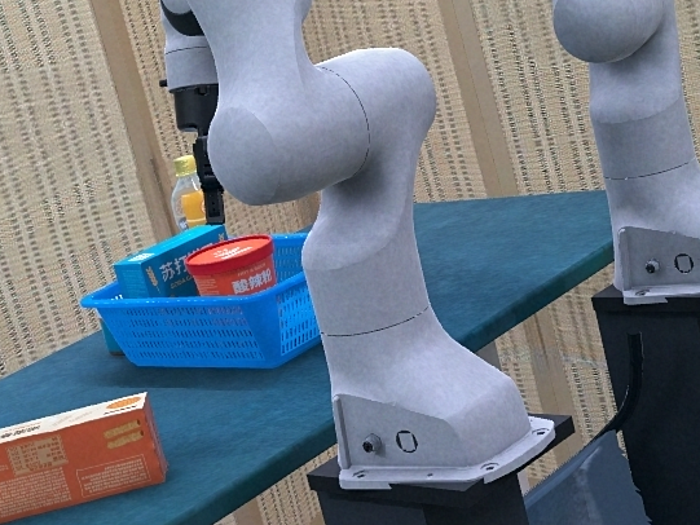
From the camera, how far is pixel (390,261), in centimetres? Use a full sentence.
From the look of it, pixel (390,261) is 153 cm from the camera.
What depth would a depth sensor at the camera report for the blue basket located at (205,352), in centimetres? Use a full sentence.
In this image, the depth of the blue basket located at (205,352) is roughly 210 cm.
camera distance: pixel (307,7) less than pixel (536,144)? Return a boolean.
true
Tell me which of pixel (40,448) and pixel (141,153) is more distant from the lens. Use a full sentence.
Given pixel (40,448) and pixel (141,153), the farther one from the lens is pixel (141,153).
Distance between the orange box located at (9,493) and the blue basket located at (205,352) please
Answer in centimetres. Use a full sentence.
The blue basket located at (205,352) lies at a distance from the orange box located at (9,493) of about 43 cm.
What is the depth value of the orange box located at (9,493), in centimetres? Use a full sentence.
The orange box located at (9,493) has a depth from the camera of 173 cm.
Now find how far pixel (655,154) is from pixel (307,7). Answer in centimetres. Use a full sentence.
The Euclidean distance from pixel (307,7) to pixel (655,154) measures 53 cm.
